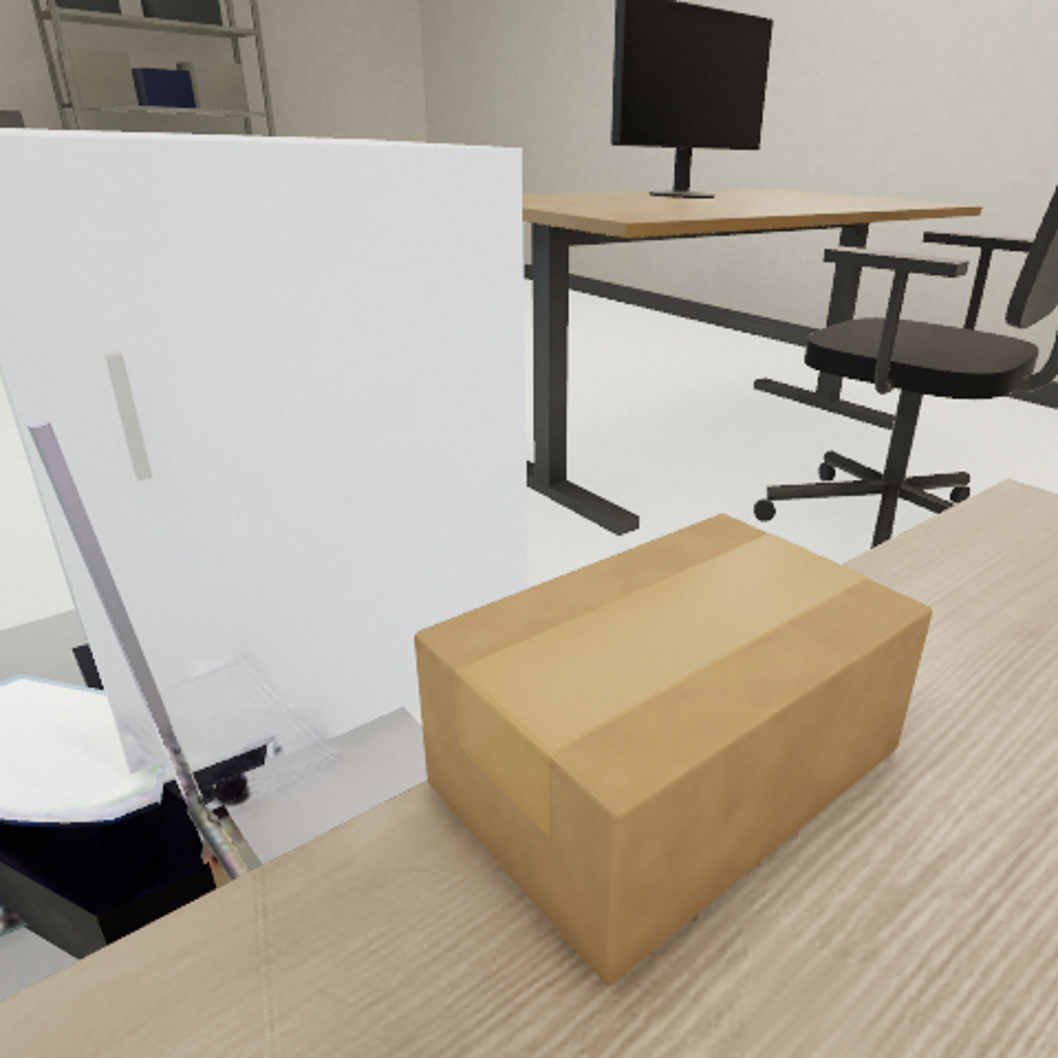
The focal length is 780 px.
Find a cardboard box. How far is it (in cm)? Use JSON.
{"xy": [671, 715], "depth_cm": 21.4}
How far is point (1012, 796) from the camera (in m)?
0.279
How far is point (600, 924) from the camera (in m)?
0.202
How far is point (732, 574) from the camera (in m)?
0.285
